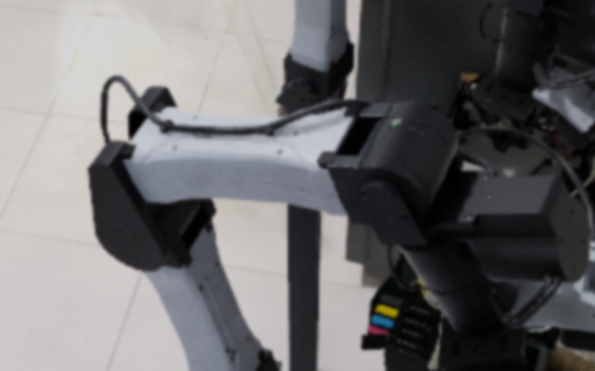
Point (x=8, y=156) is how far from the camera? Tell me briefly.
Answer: Estimated at 231.6 cm.
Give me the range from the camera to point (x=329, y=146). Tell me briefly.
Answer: Maybe 76.2 cm.
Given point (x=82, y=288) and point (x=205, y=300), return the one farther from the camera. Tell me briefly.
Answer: Point (x=82, y=288).
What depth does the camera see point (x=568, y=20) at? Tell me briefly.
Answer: 111.9 cm, roughly.
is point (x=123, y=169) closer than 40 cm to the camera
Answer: Nope
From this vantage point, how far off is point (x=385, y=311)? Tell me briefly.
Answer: Maybe 120.5 cm.
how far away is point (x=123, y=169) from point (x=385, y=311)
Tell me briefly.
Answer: They're about 44.9 cm apart.
